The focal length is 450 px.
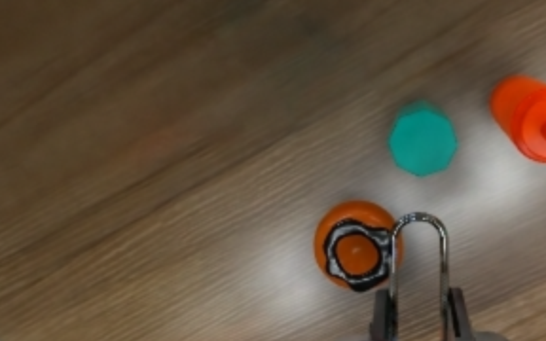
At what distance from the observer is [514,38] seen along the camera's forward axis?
0.249m

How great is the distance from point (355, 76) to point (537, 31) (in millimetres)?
117

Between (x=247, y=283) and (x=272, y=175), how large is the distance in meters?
0.085

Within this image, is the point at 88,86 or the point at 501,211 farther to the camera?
the point at 88,86

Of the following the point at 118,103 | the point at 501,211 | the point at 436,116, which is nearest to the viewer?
the point at 436,116

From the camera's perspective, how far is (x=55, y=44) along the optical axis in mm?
333

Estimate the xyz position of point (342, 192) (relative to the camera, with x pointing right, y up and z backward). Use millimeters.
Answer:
(49, -15, -308)

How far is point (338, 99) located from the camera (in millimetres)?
291

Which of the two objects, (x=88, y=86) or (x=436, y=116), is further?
(x=88, y=86)

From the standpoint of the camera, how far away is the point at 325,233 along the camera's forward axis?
11.55 inches

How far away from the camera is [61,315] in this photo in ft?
1.295

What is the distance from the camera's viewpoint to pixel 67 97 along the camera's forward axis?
0.342 meters

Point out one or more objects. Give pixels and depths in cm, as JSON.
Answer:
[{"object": "green block", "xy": [423, 143], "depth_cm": 24.3}]

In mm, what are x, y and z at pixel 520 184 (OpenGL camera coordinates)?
(164, -10, -271)

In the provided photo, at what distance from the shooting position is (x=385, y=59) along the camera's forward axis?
0.276m

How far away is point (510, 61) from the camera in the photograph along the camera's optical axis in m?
0.253

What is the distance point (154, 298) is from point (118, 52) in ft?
0.574

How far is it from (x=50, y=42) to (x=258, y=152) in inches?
5.67
